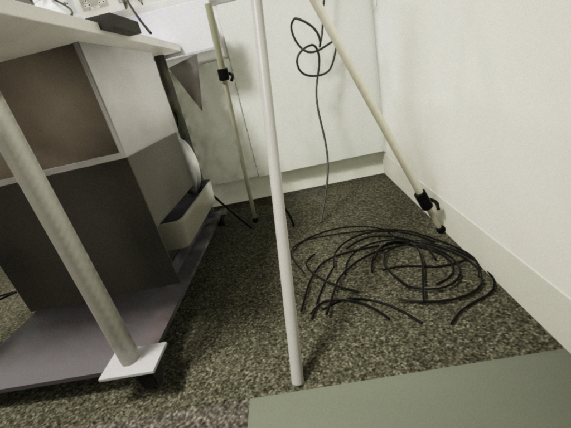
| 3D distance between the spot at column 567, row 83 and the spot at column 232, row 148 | 124 cm. |
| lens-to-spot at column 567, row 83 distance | 48 cm. |
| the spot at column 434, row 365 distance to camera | 62 cm. |
